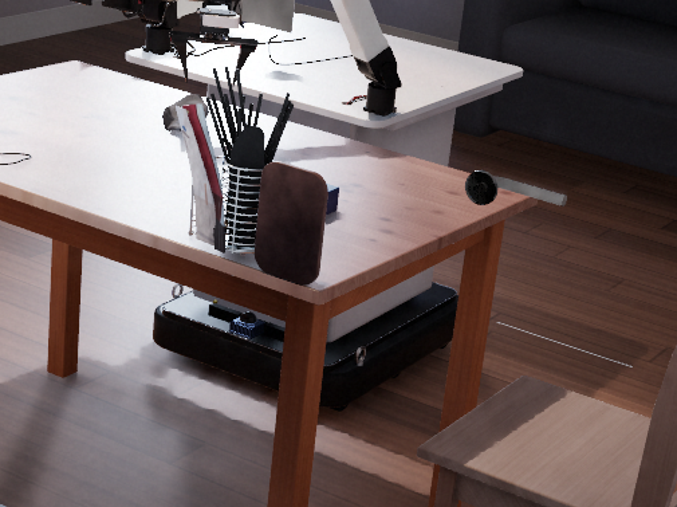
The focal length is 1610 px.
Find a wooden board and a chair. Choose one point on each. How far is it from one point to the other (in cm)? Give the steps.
Wooden board: at (280, 216), depth ~ 251.0 cm
Chair: at (491, 456), depth ~ 271.7 cm
Difference in the image plane ~ 52.3 cm
Depth difference = 271.7 - 251.0 = 20.7 cm
Total distance = sqrt(difference in the image plane**2 + depth difference**2) = sqrt(52.3**2 + 20.7**2) = 56.2 cm
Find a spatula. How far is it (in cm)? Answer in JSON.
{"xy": [248, 138], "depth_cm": 253.8}
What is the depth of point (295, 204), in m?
2.49
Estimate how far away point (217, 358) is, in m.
3.85
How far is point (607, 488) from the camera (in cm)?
265.4
